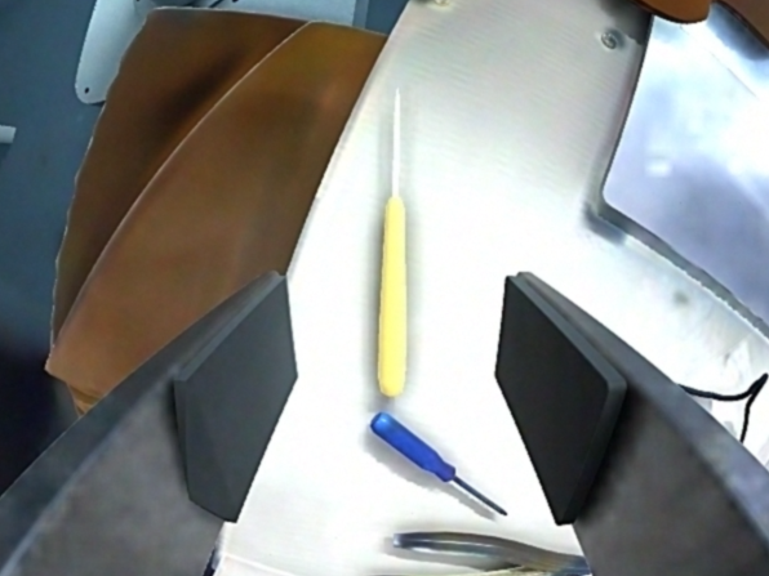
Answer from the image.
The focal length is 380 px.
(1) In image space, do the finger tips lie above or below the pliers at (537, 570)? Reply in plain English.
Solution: The finger tips appear above the pliers at (537, 570) in the photo.
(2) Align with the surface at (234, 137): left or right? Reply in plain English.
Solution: Left, judging by the image.
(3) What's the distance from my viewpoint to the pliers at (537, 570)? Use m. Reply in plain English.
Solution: About 0.196 metres from the camera.
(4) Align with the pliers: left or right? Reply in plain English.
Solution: The answer is right.
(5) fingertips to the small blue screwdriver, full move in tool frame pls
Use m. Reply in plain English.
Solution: Head 0.004 metres right, 0.077 metres down and 0.046 metres forward.
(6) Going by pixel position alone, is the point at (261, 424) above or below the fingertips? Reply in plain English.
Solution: In the shot, the point at (261, 424) is below the fingertips.
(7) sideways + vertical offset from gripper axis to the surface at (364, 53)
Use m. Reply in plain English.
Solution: The in-plane displacement from the gripper axis to the surface at (364, 53) amounts to 0.020 metres left and 0.119 metres up.
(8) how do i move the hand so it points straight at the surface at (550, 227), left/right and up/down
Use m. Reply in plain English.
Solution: 0.066 metres right and 0.018 metres up, roughly.
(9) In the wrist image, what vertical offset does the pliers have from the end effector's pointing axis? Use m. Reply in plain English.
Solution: I'd say 0.183 metres down.
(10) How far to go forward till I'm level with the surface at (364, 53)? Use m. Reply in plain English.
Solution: About 0.153 metres.
